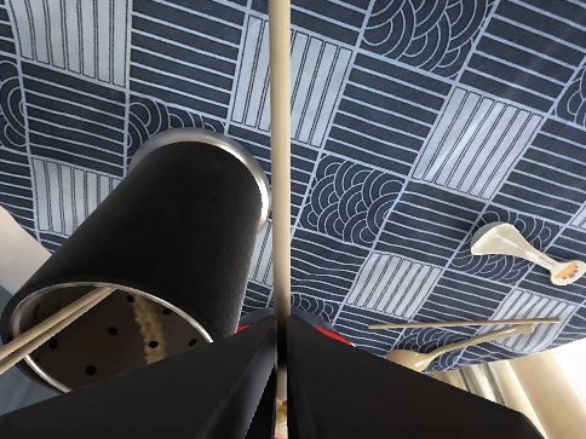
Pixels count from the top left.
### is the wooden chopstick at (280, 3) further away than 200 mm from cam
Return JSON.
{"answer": false}

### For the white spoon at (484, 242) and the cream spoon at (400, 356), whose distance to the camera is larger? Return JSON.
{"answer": "cream spoon"}

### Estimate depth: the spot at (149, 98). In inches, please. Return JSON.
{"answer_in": 10.8}

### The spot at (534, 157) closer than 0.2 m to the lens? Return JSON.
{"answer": false}

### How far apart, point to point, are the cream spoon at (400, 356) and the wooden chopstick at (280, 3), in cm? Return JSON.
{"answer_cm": 40.4}

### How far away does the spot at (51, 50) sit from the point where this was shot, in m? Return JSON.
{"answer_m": 0.256}

